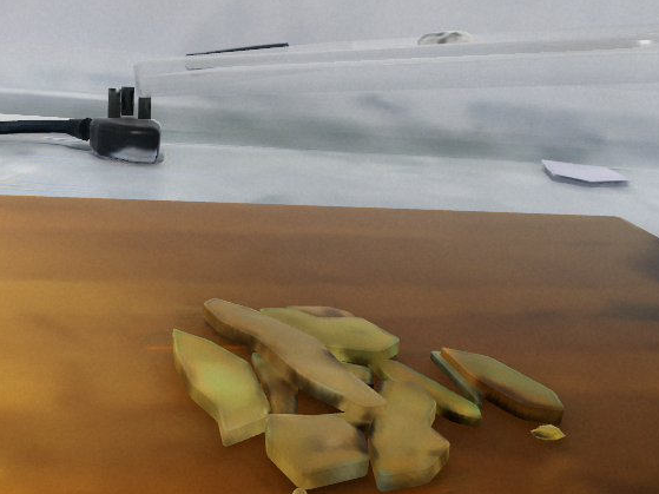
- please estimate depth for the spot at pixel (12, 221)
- 0.296 m.
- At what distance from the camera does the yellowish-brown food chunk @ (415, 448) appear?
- 0.170 m.
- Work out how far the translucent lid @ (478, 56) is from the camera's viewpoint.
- 0.240 m.
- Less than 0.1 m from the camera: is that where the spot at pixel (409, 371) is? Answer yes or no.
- No.
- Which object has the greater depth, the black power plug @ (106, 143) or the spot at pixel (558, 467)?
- The black power plug @ (106, 143).
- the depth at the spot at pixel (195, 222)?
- 0.313 m.
